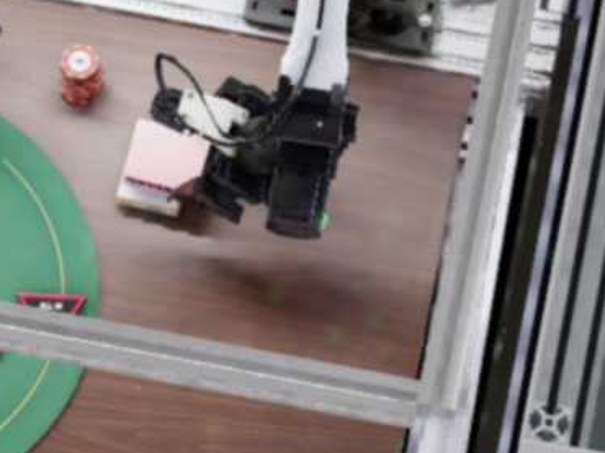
1. From where this photo was taken, how far away is the point at (425, 311) (meters)? Round it. Tell me briefly.
4.2 meters from the camera.
2. whats closer to the camera the point at (15, 148) or the point at (241, 386)
Tell me briefly.
I'd say the point at (241, 386).
3. does the point at (520, 36) exceed 1 meter in distance from the camera
Answer yes or no.
yes
4. Need to know the nearer one: the point at (44, 247) or the point at (440, 358). Tell me briefly.
The nearer one is the point at (440, 358).
5. i need the depth for the point at (455, 262)
Use meters. Round it. Tell me briefly.
Looks like 3.1 meters.
